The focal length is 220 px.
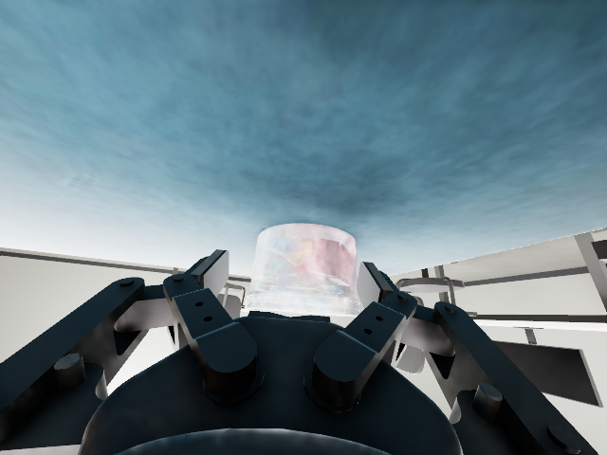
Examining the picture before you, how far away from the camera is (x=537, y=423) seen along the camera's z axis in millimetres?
52

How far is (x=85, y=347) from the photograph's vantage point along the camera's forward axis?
0.06 metres

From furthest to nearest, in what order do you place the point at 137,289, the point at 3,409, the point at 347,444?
the point at 137,289 → the point at 3,409 → the point at 347,444

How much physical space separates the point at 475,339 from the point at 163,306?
0.12 m

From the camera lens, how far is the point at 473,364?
69 mm

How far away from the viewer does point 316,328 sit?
0.08 metres

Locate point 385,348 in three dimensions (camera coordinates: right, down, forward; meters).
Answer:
(0.025, 0.036, 0.066)

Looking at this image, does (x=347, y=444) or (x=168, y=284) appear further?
(x=168, y=284)

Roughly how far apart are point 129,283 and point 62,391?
4.0 cm

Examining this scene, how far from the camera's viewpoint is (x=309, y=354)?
0.217ft

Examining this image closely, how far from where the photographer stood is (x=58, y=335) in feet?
0.21

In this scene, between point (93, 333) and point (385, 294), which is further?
point (385, 294)

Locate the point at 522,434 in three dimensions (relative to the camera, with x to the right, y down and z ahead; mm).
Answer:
(51, 48, 51)

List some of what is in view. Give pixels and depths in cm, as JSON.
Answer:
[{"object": "clear jar", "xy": [318, 271], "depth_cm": 16.2}]

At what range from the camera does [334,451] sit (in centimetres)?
2.3

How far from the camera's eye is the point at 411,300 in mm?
98
